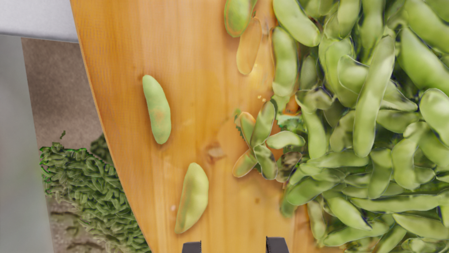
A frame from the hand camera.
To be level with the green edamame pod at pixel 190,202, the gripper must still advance 59 mm.
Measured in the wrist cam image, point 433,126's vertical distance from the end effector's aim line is 61 mm up.
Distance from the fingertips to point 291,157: 68 mm.
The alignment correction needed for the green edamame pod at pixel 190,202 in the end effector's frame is 25 mm to the left and 10 mm down.
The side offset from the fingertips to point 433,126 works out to 92 mm to the right.
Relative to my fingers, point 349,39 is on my right.
